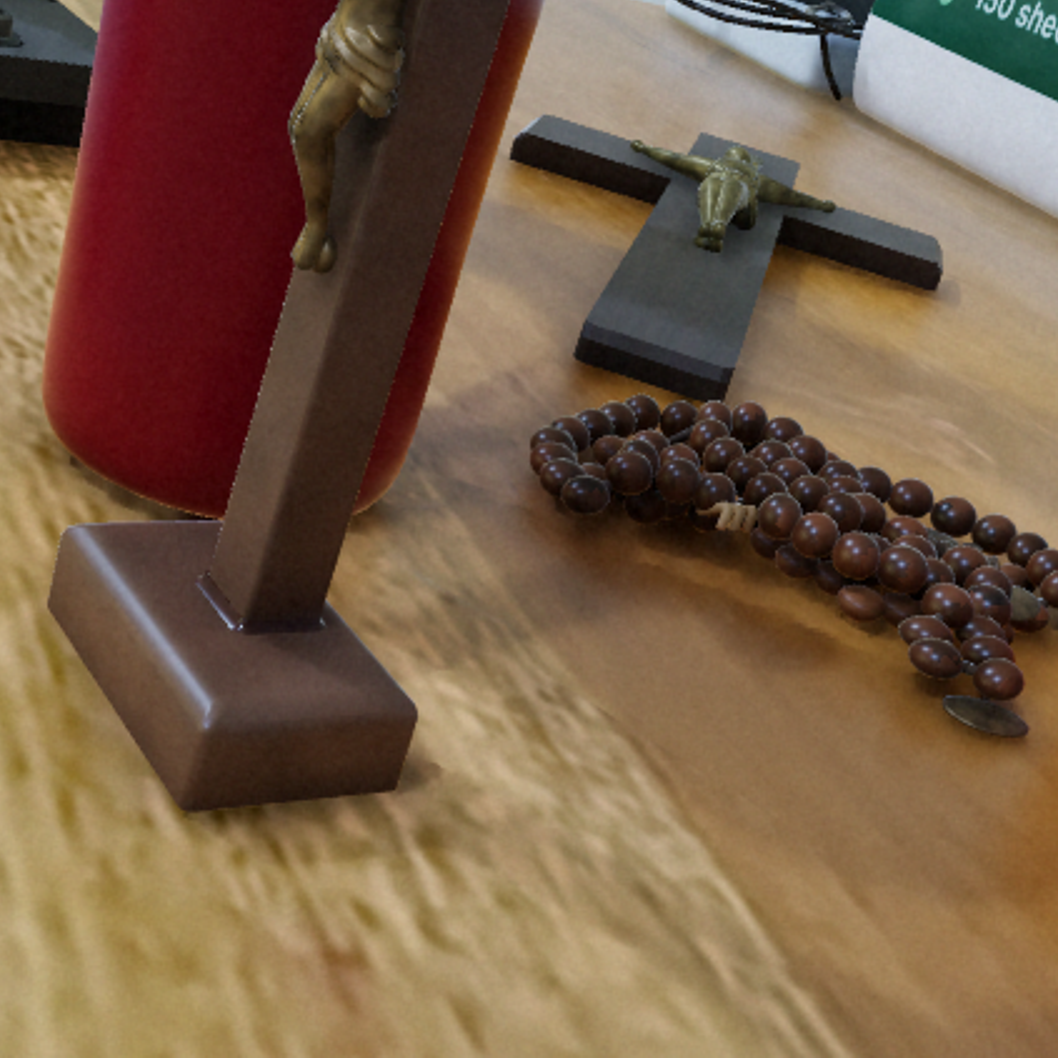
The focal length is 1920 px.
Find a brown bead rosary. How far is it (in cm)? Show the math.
Location: (791, 493)
Opposite edges: (575, 415), (1040, 630)
Span in pixels = sqrt((1040 - 575)**2 + (630 - 415)**2) = 512 px
Physical span ~ 10.1 cm
Distance from the camera = focal length * physical span / span in pixels = 1920 * 10.1 / 512 = 37.9 cm
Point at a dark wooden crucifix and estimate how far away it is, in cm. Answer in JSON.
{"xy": [669, 341], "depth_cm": 45.3}
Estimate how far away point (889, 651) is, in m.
0.351
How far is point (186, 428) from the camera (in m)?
0.313
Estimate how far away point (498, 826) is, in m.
0.264
